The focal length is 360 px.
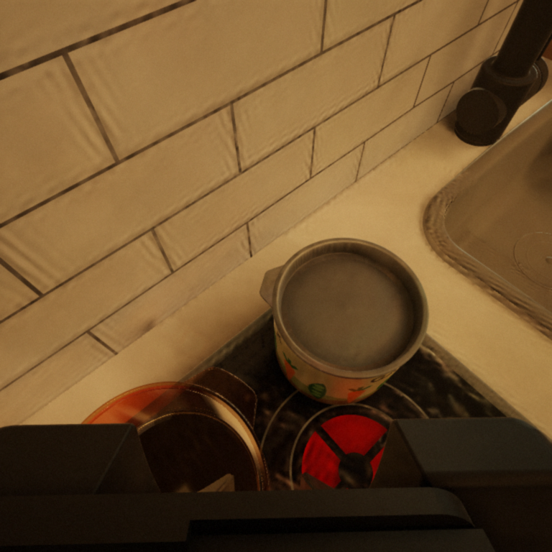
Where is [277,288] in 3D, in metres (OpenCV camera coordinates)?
(0.001, 0.005, 0.158)

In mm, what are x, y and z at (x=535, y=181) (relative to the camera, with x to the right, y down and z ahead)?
(255, -93, 359)

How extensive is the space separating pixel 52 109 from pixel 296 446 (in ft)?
0.55

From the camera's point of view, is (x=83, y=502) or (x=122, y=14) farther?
(x=122, y=14)

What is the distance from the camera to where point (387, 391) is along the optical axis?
0.19 meters

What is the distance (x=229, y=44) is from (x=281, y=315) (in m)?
0.10

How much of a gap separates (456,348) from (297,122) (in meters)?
0.15

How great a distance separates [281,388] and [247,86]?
5.61 inches

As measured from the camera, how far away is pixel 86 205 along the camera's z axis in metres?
0.13

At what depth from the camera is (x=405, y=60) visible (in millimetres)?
208

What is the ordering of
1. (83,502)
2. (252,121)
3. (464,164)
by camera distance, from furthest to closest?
(464,164)
(252,121)
(83,502)

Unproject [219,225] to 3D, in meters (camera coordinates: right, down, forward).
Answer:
(-0.030, -0.027, 0.191)

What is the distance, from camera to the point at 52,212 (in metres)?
0.12

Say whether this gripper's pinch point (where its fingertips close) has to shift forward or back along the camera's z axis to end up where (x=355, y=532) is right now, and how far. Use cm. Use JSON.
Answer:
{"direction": "back", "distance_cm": 11.0}

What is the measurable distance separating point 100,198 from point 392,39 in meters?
0.16

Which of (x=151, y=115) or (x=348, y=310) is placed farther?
(x=348, y=310)

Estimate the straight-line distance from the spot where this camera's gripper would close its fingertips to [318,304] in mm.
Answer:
76

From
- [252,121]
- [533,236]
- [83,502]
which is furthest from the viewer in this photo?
[533,236]

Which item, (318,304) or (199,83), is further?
(318,304)

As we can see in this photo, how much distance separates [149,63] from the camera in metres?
0.11

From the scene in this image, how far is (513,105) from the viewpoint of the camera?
0.26 metres

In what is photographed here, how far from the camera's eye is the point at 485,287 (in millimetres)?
221

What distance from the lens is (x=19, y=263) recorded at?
127mm

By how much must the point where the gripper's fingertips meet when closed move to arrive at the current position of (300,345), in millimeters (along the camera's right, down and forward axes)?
(14, -54, 8)

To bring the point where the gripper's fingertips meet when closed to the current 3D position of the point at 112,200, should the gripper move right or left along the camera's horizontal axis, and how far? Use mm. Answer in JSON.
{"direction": "left", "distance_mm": 57}

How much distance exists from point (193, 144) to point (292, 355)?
0.09 meters

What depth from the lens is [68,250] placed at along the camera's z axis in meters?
0.14
